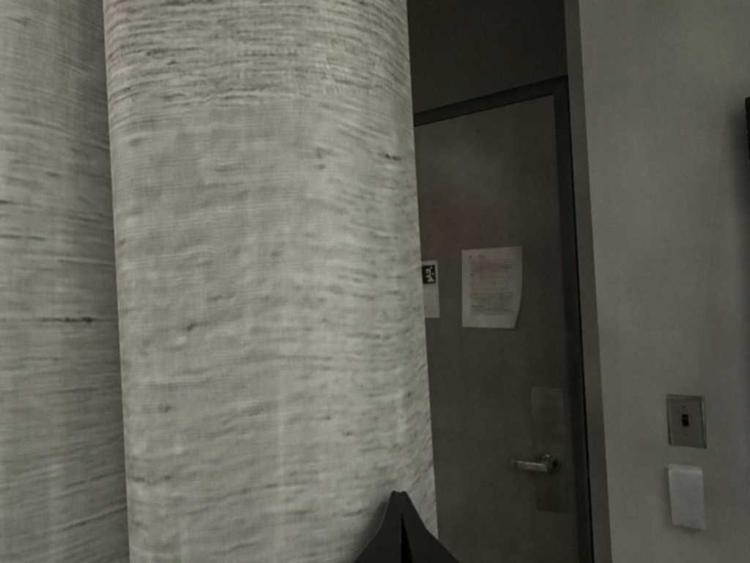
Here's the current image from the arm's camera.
- Along the approach direction, how far is the surface at (85, 104) past the fingertips? Report lengths in millimetres. Spell it out.
- fifty millimetres
- Along the approach direction, how far is the surface at (384, 397) past the fingertips? Report lengths in millimetres. Spell it out.
- eight millimetres
- Along the approach direction, how far is the surface at (428, 442) past the fingertips? Report lengths in millimetres. Spell it out.
- thirty-eight millimetres
- is the surface at (428, 442) left of the jaws
- no
- vertical offset of the surface at (85, 104) from the tool axis in the gripper's frame? Report lengths in millimetres. Spell it out.
- one hundred sixty-seven millimetres up
- Compute the x-y correction (end-effector frame, no approach) needed to point the gripper at the surface at (384, 397). Report lengths in millimetres. Spell it out.
- six millimetres to the left / thirty-nine millimetres up
- left shift needed to align gripper with the surface at (85, 104)?
- yes
